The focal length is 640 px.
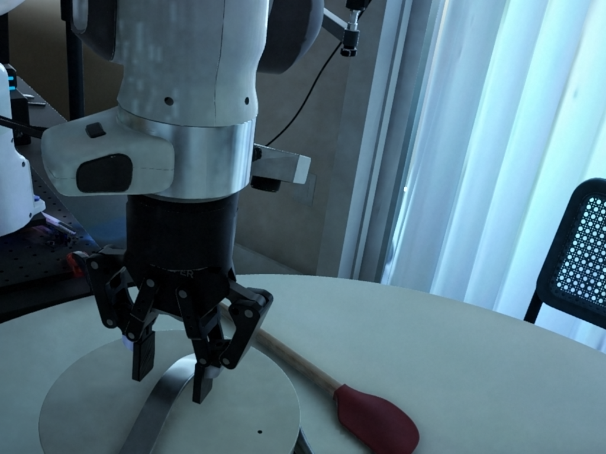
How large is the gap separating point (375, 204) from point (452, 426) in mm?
1404

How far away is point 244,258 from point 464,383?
62.16 inches

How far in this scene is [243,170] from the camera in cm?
40.6

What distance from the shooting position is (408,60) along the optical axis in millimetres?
1865

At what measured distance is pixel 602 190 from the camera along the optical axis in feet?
3.972

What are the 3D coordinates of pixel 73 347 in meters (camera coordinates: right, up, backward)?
(-0.269, -0.141, -0.750)

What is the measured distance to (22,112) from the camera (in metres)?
1.270

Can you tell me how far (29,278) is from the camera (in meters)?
0.864

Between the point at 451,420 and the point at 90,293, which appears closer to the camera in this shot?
the point at 451,420

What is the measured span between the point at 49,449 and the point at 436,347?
0.517 m

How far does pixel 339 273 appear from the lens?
2.085 m

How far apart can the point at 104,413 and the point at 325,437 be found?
0.260m

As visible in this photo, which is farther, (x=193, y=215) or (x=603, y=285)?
(x=603, y=285)

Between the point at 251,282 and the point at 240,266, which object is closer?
the point at 251,282

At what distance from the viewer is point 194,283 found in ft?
1.461

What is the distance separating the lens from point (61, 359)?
28.74 inches

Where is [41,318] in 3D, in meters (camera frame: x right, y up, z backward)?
(-0.323, -0.113, -0.792)
